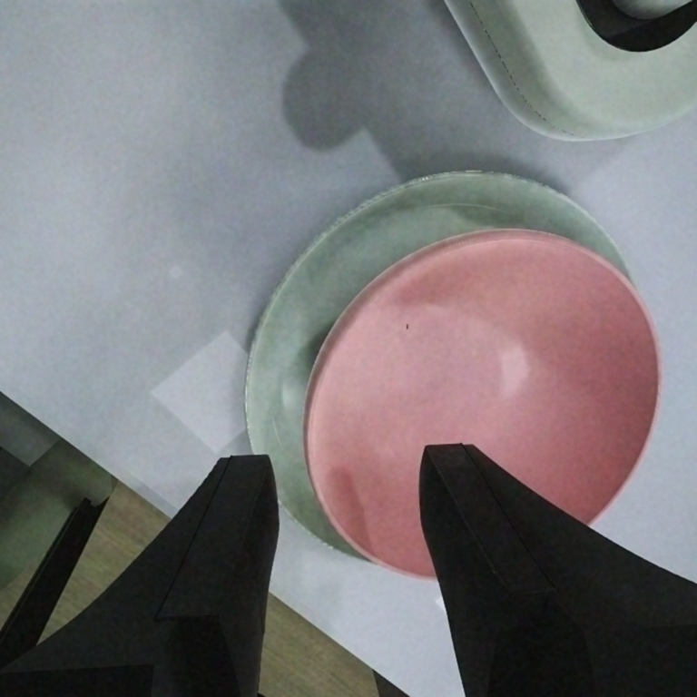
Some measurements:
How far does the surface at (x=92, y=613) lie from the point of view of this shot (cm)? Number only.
6.4

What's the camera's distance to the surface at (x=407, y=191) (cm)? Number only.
18.1

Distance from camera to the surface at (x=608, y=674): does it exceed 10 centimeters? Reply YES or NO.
NO

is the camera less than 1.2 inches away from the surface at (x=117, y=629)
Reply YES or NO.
NO

